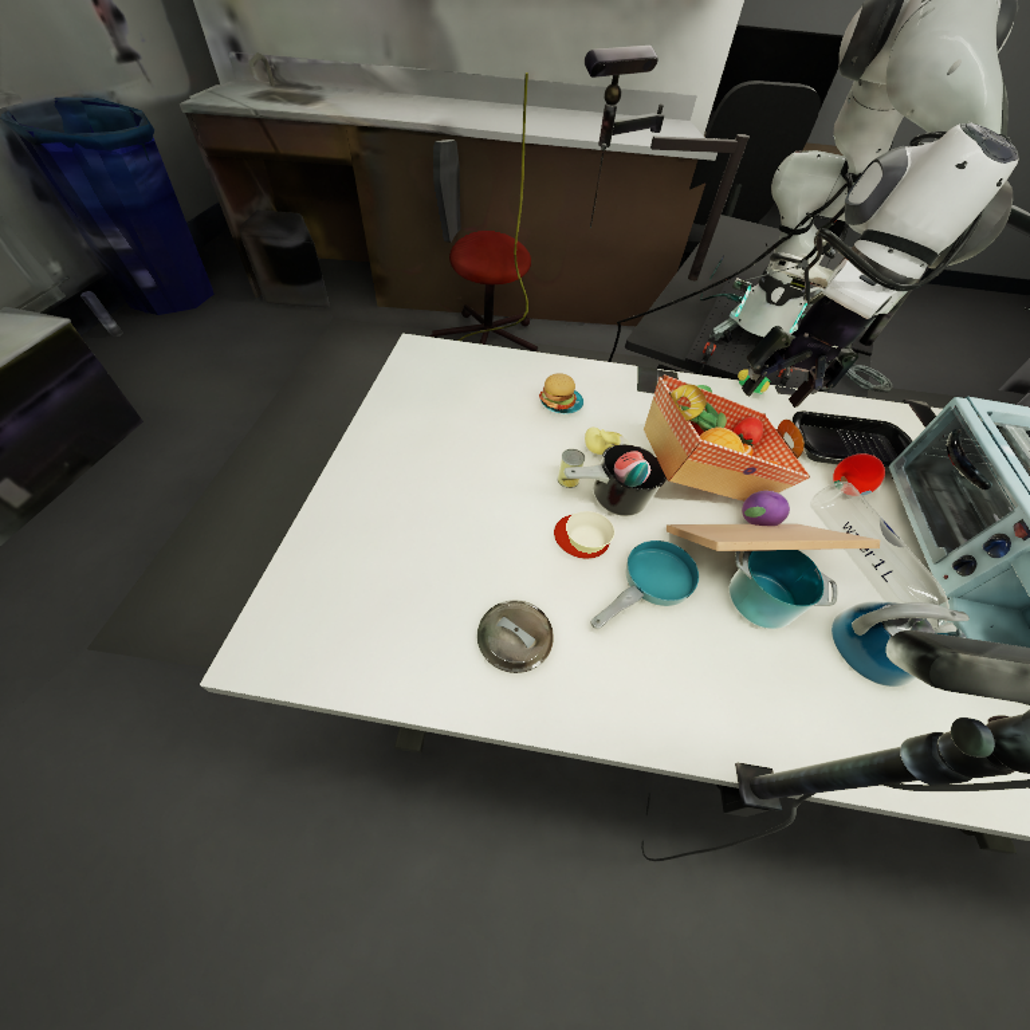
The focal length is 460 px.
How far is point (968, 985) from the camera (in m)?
1.045
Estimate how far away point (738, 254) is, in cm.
176.2
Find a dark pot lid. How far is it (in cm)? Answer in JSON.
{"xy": [504, 625], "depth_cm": 67.8}
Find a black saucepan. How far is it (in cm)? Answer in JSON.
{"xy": [610, 491], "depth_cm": 80.8}
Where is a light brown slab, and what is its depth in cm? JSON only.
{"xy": [704, 534], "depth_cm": 72.5}
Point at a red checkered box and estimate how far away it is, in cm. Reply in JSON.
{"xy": [679, 432], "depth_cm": 76.8}
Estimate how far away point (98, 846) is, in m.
1.104
